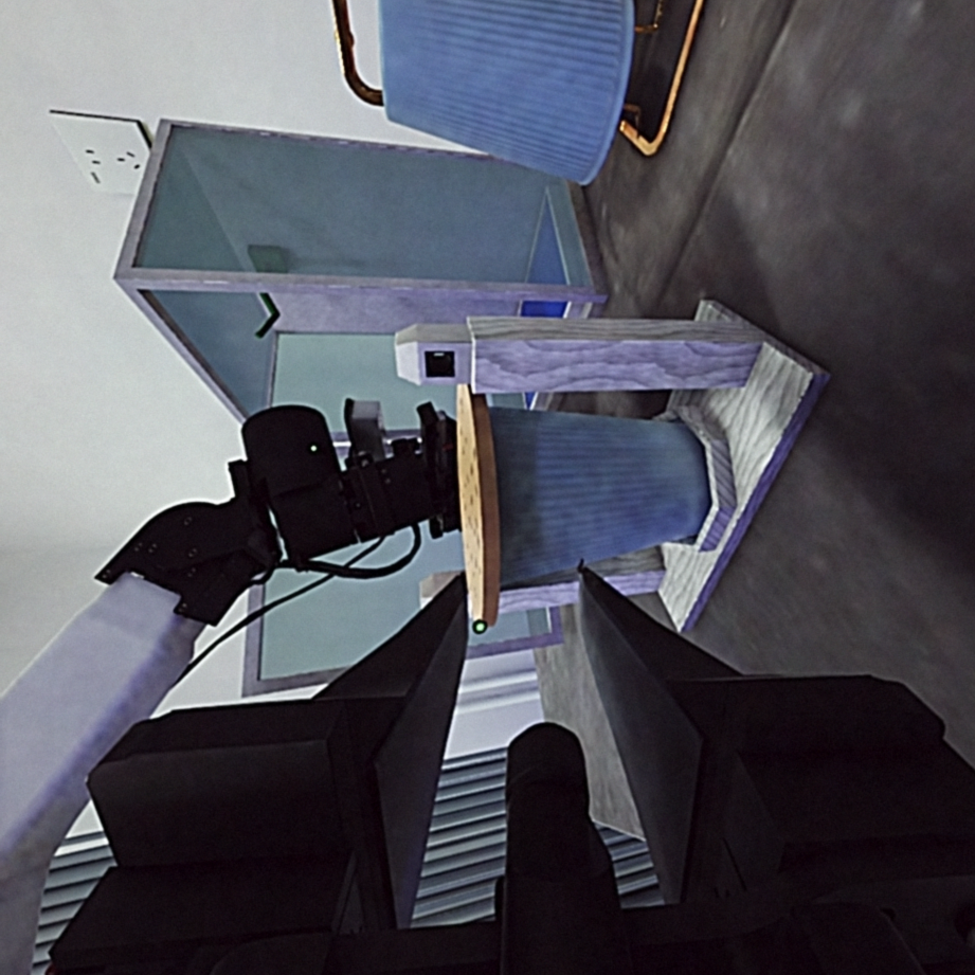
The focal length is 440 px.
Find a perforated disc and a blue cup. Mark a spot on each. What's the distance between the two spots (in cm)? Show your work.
Perforated disc: at (489, 574), depth: about 14.8 cm
Blue cup: at (445, 41), depth: about 18.3 cm
Offset across the image: about 21.4 cm
Depth offset = 18.3 - 14.8 = 3.5 cm
Total distance = sqrt(offset across the image^2 + depth offset^2) = sqrt(21.4^2 + 3.5^2) = 21.7 cm
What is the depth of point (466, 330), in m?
0.153
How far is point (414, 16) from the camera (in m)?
0.179
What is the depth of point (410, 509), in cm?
33.3
